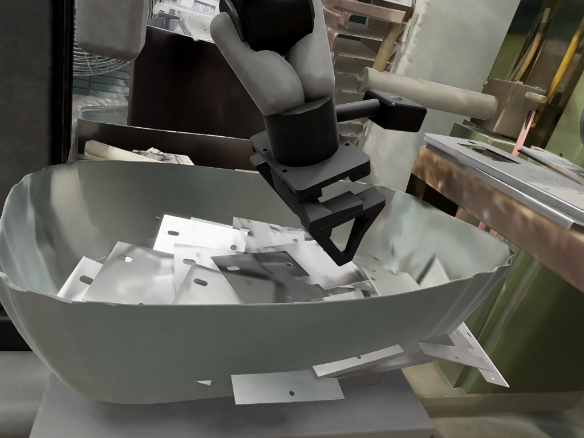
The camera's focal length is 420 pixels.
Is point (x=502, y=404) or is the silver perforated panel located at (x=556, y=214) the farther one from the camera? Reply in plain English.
I'd go with point (x=502, y=404).
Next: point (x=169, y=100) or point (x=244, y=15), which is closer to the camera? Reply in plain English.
Point (x=244, y=15) is closer.
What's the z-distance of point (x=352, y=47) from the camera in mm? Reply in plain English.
1608 millimetres.
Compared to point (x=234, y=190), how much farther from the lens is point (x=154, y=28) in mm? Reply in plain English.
I'd say 598 millimetres.
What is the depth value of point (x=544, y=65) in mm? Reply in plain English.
1058 millimetres, roughly.
